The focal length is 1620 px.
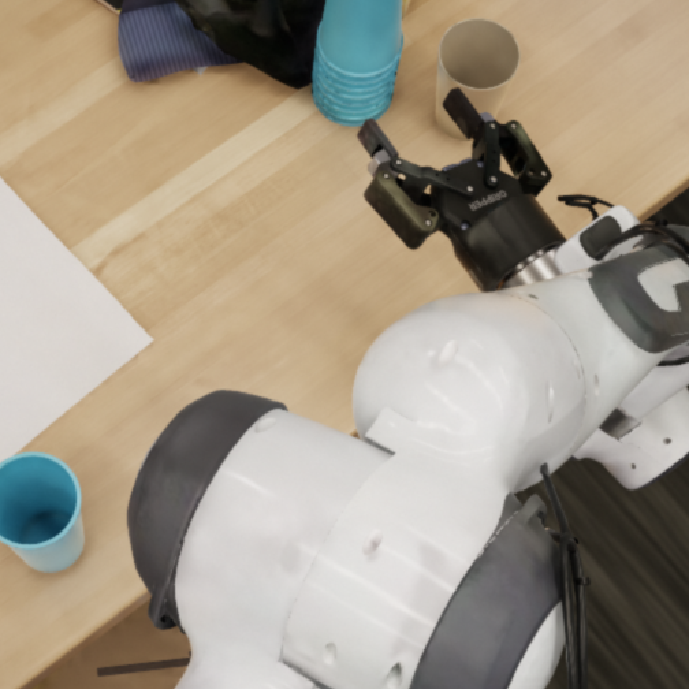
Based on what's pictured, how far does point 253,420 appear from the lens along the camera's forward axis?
75.4 centimetres

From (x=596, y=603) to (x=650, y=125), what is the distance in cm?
106.3

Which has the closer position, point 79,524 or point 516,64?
point 79,524

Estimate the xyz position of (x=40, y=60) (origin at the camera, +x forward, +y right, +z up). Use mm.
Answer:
(1517, -284, 265)

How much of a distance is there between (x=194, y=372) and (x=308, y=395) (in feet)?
0.332

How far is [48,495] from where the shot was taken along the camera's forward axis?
132.8 centimetres

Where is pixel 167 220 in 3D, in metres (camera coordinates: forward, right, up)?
(1.466, -0.160, 0.112)

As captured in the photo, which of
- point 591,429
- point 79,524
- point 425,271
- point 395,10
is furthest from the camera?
point 425,271

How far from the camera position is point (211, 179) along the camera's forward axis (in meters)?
1.483

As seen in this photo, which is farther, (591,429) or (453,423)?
(591,429)

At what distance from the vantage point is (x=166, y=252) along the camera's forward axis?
145.5 centimetres

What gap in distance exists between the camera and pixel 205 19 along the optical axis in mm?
1483

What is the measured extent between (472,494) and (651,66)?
0.901 meters

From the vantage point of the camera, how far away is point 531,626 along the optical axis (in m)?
0.703

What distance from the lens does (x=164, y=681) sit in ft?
5.389

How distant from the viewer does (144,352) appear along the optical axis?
4.660 ft

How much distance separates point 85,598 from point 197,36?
53.3 centimetres

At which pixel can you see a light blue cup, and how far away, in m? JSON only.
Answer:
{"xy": [367, 47], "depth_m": 1.389}
